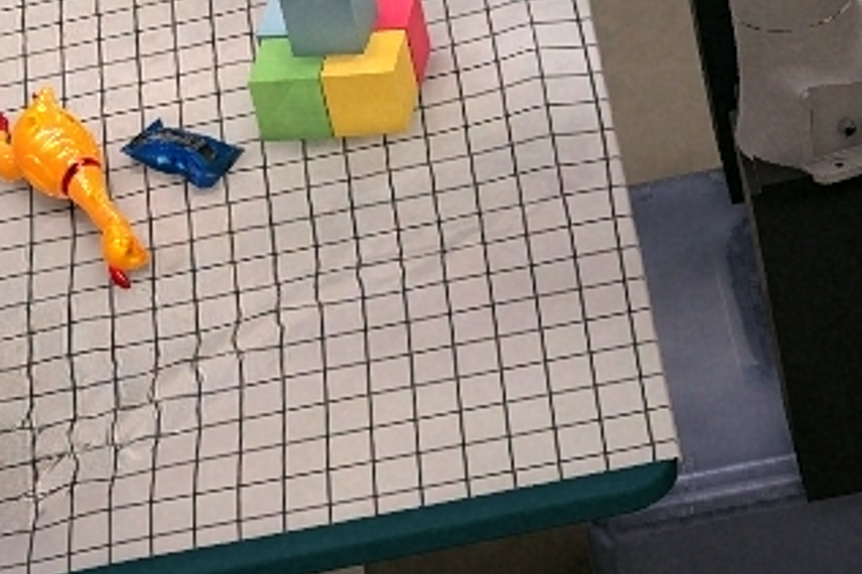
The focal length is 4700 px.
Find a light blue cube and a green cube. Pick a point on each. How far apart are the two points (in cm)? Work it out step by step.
Light blue cube: at (330, 25), depth: about 440.2 cm
Green cube: at (278, 85), depth: about 441.1 cm
Gap across the image: about 7.4 cm
Depth gap = 441.1 - 440.2 = 0.9 cm
Total distance = sqrt(gap across the image^2 + depth gap^2) = sqrt(7.4^2 + 0.9^2) = 7.5 cm
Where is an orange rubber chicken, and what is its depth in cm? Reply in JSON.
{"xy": [61, 153], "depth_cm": 441.8}
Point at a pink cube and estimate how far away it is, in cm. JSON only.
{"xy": [406, 1], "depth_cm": 447.1}
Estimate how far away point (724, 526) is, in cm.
446.4
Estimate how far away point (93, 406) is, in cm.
416.0
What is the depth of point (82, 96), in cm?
459.1
